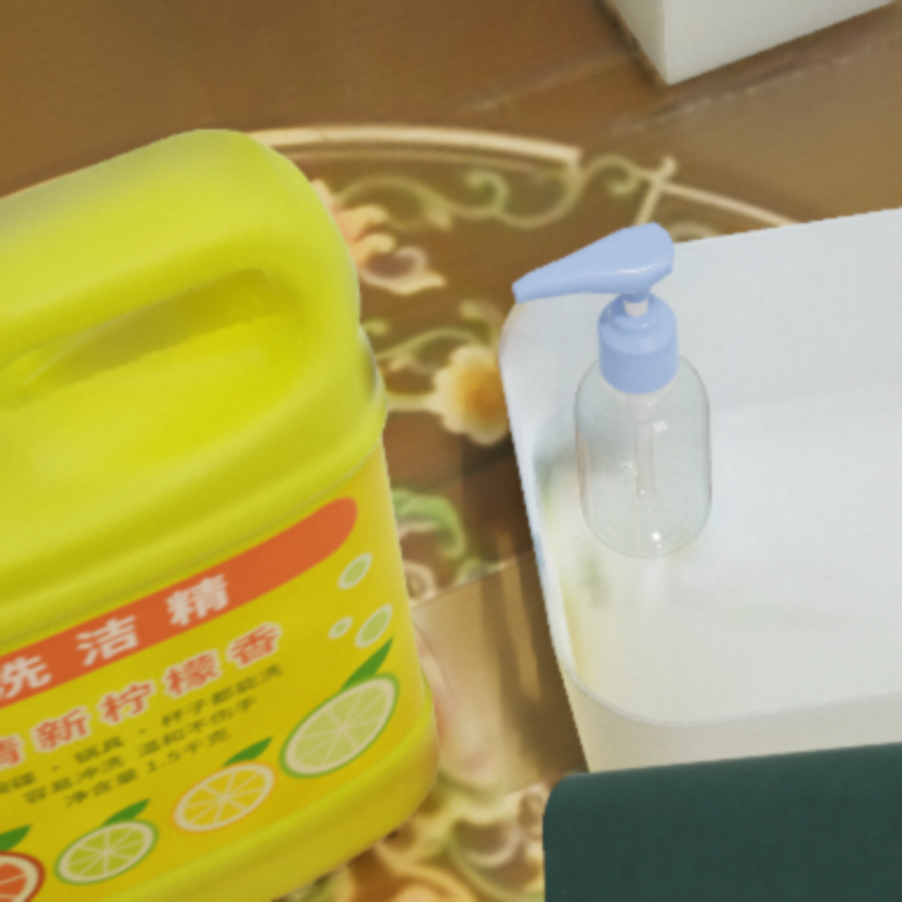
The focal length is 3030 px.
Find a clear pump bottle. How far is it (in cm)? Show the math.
Pixel: (668, 485)
Edge pixels: (578, 461), (711, 454)
Size in pixels = √((711 − 578)² + (461 − 454)²) = 133 px
Real size ≈ 3.5 cm
Depth = focal length × real size ÷ size in pixels = 3030 × 3.5 ÷ 133 = 79.7 cm
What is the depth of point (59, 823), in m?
0.675
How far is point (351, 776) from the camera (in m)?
0.721
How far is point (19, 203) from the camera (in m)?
0.584
